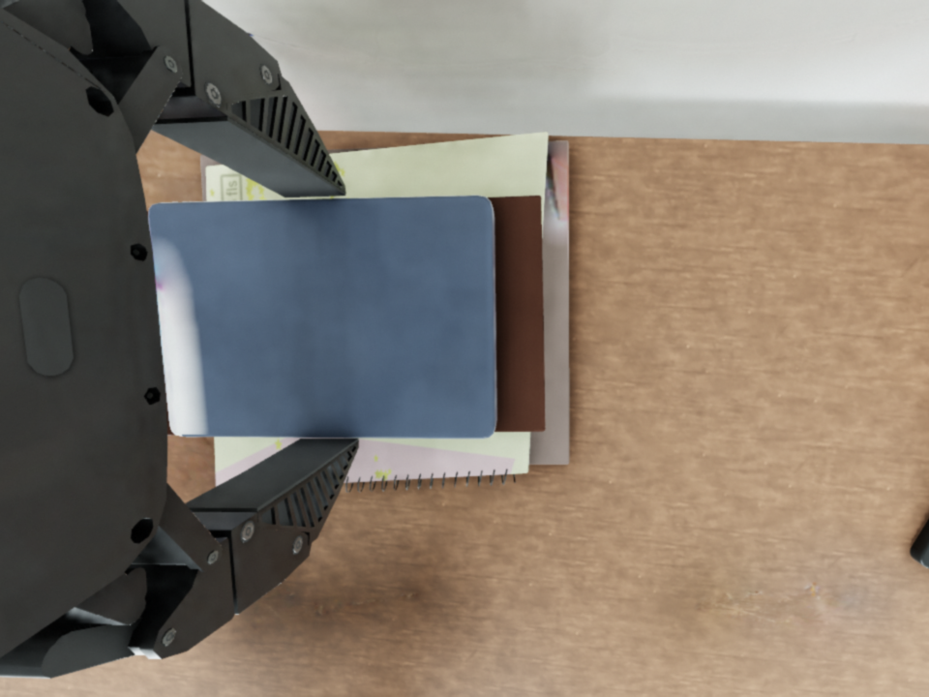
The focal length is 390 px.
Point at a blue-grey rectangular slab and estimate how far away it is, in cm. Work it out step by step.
Location: (387, 316)
Endpoints: (321, 198), (324, 437)
Apparent size = sqrt((324 - 321)^2 + (437 - 198)^2) = 239 px
True size ≈ 10.4 cm
Depth = focal length * true size / apparent size = 390 * 10.4 / 239 = 17.0 cm
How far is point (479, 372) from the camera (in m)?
0.168
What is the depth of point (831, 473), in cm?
25.9
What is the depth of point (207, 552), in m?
0.095
